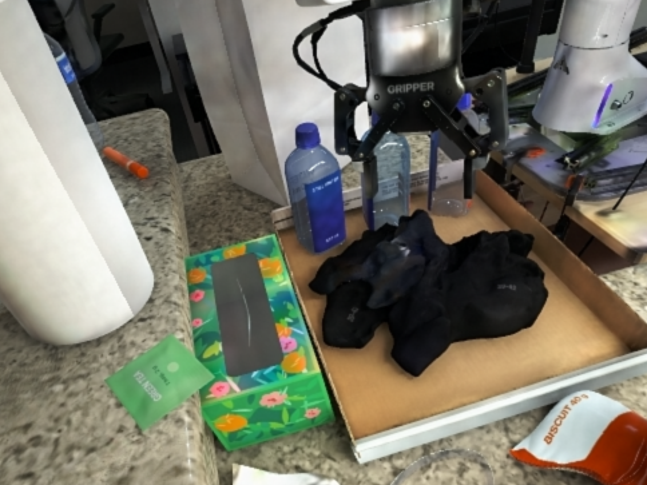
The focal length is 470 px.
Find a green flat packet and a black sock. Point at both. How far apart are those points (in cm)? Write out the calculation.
Green flat packet: pixel (134, 386), depth ≈ 42.4 cm
Black sock: pixel (496, 293), depth ≈ 52.8 cm
Gap in the image plane ≈ 37.7 cm
Depth gap = 52.8 - 42.4 = 10.4 cm
Straight-line distance = √(gap in the image plane² + depth gap²) = √(37.7² + 10.4²) = 39.1 cm
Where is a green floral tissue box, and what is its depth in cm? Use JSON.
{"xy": [269, 360], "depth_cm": 45.9}
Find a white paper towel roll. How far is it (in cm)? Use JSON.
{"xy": [35, 165], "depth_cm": 35.7}
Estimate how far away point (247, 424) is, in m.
0.47
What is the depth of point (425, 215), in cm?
61.8
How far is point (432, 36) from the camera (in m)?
0.35
